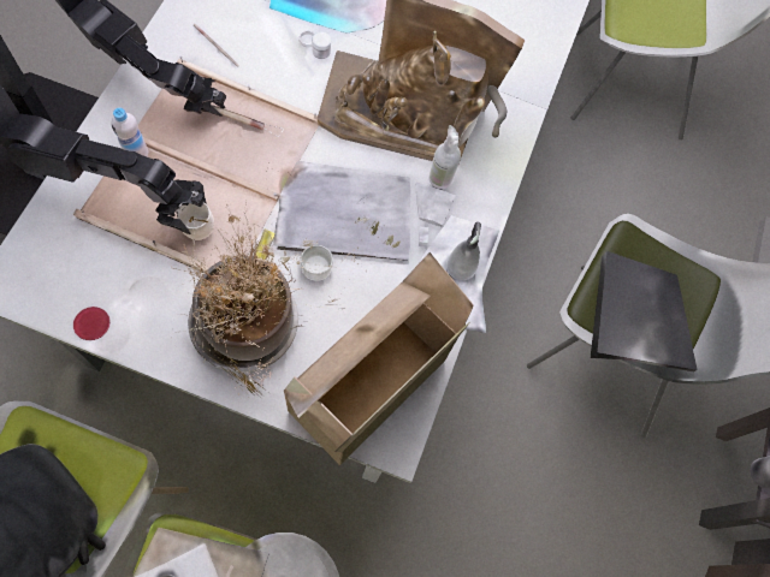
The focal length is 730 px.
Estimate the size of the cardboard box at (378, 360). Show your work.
Physical size ≈ 47.8 cm
Edges: (306, 430), (458, 285)
Size in pixels = √((458 − 306)² + (430 − 285)²) = 210 px
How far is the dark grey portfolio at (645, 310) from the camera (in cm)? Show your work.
Physical size ≈ 25.5 cm
Edges: (596, 304), (685, 316)
Size in pixels = √((685 − 596)² + (316 − 304)²) = 90 px
Distance from the camera = focal length × physical size / size in pixels = 730 × 25.5 / 90 = 206.8 cm
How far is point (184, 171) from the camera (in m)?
2.017
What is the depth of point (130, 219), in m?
1.949
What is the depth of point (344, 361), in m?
1.587
